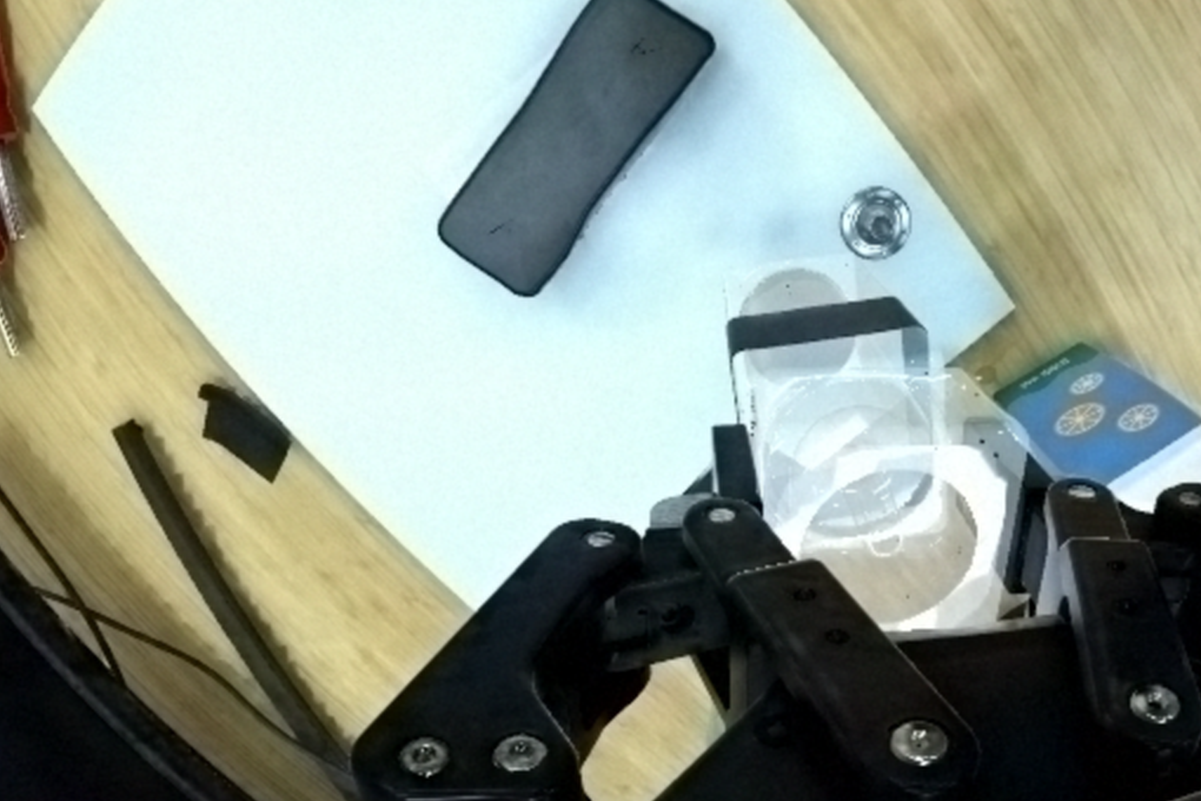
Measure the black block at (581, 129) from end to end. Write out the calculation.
Physical size ~ 12.4 cm
Endpoints: (483, 273), (667, 5)
Apparent size = sqrt((667 - 483)**2 + (273 - 5)**2) = 325 px
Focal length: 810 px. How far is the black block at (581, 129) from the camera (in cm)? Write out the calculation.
Depth = focal length * physical size / apparent size = 810 * 12.4 / 325 = 30.9 cm
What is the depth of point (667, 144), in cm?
32.4
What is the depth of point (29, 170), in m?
0.314
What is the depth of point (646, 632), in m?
0.115
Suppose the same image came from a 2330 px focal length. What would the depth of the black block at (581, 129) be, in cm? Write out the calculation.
Depth = focal length * physical size / apparent size = 2330 * 12.4 / 325 = 88.9 cm
